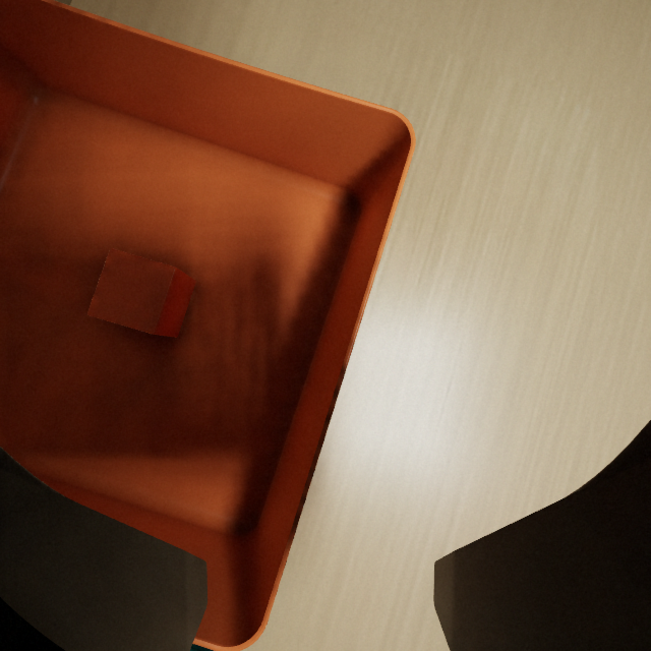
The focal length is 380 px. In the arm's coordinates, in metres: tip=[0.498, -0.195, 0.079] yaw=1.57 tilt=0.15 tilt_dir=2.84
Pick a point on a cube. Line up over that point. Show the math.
Cube: pixel (121, 299)
Where the gripper would land: (315, 467)
Offset right in the image ≈ -0.082 m
Offset up in the image ≈ 0.080 m
Image right, in the arm's axes = (cos(yaw), sin(yaw)) = (cos(1.57), sin(1.57)) = (0.001, 1.000)
Image up, in the arm's axes = (-sin(yaw), cos(yaw)) = (-1.000, 0.001)
Move = offset right × image right + offset up × image up = -0.082 × (0.001, 1.000) + 0.080 × (-1.000, 0.001) = (-0.080, -0.082) m
New position = tip + move = (0.498, -0.195) + (-0.080, -0.082) = (0.418, -0.277) m
Length of the move = √((-0.080)² + (-0.082)²) = 0.115 m
Lined up before moving (within 0.02 m)? 0.115 ≥ 0.02, so no
